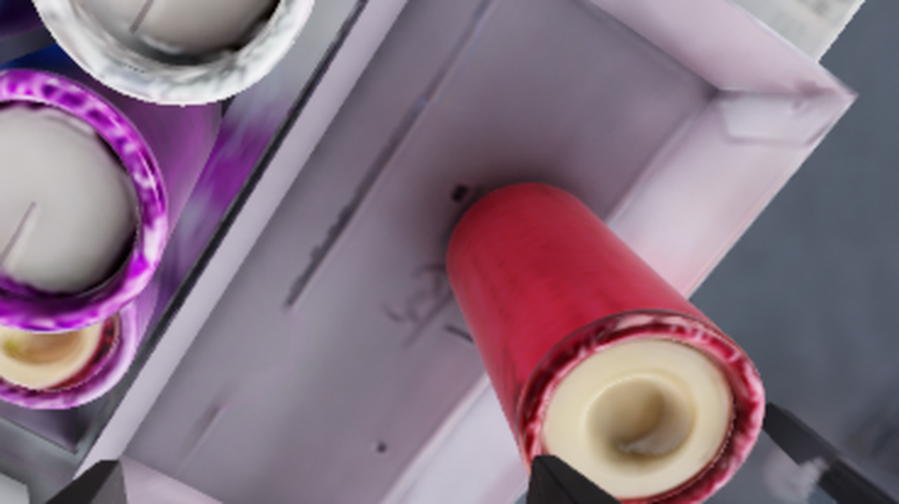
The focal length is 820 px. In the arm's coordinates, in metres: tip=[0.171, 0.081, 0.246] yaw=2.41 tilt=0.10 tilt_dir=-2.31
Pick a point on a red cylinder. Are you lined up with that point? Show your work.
Red cylinder: at (542, 305)
Where the gripper would land: (317, 179)
Error right in the picture ≈ 0.051 m
Error up in the picture ≈ -0.007 m
Picture right, in the arm's axes = (cos(yaw), sin(yaw)) = (cos(2.41), sin(2.41)) = (-0.744, 0.668)
Picture up, in the arm's axes = (-sin(yaw), cos(yaw)) = (-0.668, -0.744)
Move = error right × picture right + error up × picture up = 0.051 × (-0.744, 0.668) + (-0.007) × (-0.668, -0.744) = (-0.033, 0.039) m
Goal = tip + move = (0.171, 0.081) + (-0.033, 0.039) = (0.138, 0.120) m
Length of the move = √((-0.033)² + 0.039²) = 0.051 m
Lined up (within 0.02 m)? 0.051 ≥ 0.02, so no
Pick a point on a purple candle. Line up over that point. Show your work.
Purple candle: at (42, 186)
Where the gripper would land: (317, 179)
Error right in the picture ≈ -0.054 m
Error up in the picture ≈ 0.027 m
Picture right, in the arm's axes = (cos(yaw), sin(yaw)) = (cos(2.41), sin(2.41)) = (-0.744, 0.668)
Picture up, in the arm's axes = (-sin(yaw), cos(yaw)) = (-0.668, -0.744)
Move = error right × picture right + error up × picture up = -0.054 × (-0.744, 0.668) + 0.027 × (-0.668, -0.744) = (0.022, -0.056) m
Goal = tip + move = (0.171, 0.081) + (0.022, -0.056) = (0.193, 0.025) m
Length of the move = √(0.022² + (-0.056)²) = 0.060 m
Lined up before moving (within 0.02 m)? 0.060 ≥ 0.02, so no
